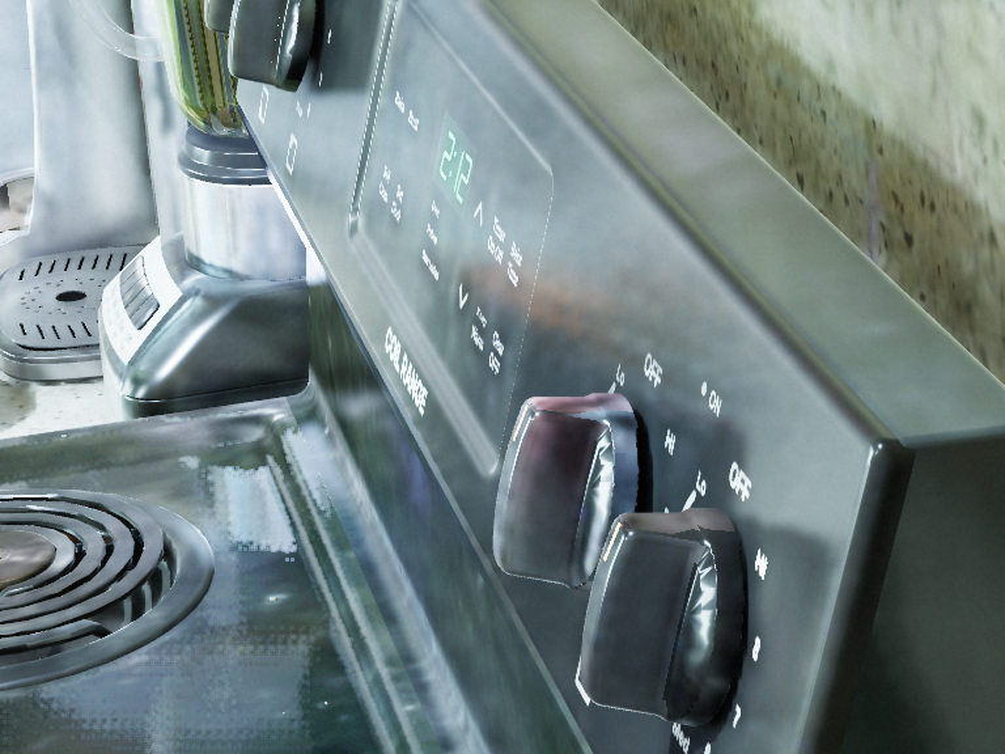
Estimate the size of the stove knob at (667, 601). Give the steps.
Real size ≈ 4.8 cm
Edges: (649, 714), (683, 510)
Apparent size = √((683 - 649)² + (714 - 510)²) = 207 px
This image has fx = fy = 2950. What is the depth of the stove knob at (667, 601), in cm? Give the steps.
Distance from the camera = focal length × real size / apparent size = 2950 × 4.8 / 207 = 68.4 cm
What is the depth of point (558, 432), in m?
0.745
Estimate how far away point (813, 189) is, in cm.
97.8
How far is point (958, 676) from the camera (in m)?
0.636
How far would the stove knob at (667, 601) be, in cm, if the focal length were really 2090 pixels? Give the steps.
Distance from the camera = focal length × real size / apparent size = 2090 × 4.8 / 207 = 48.5 cm
